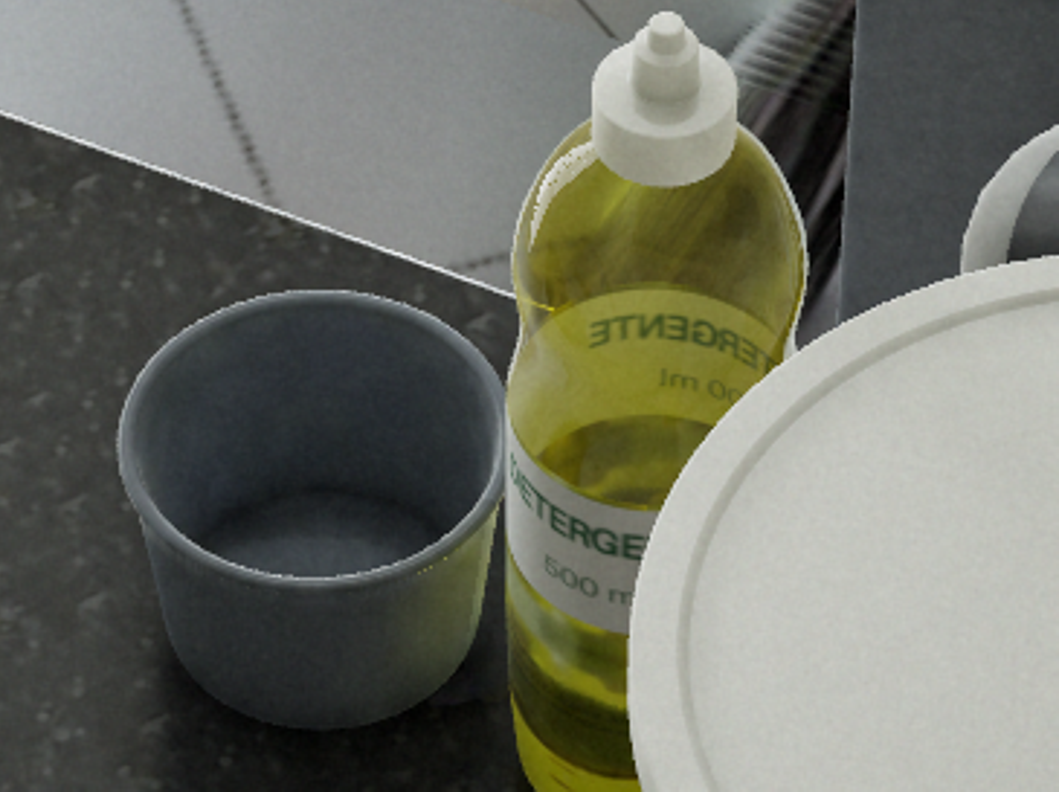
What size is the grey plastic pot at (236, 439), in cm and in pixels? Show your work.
Real size ≈ 10.0 cm
Edge pixels: (311, 290), (311, 727)
Apparent size = 727 - 290 = 437 px
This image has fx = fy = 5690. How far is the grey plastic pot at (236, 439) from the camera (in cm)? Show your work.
Distance from the camera = focal length * real size / apparent size = 5690 * 10.0 / 437 = 130.2 cm
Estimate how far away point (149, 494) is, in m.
1.30
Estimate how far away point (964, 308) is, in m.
1.11
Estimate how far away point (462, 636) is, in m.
1.30
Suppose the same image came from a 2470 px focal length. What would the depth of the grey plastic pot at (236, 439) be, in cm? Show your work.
Distance from the camera = focal length * real size / apparent size = 2470 * 10.0 / 437 = 56.5 cm
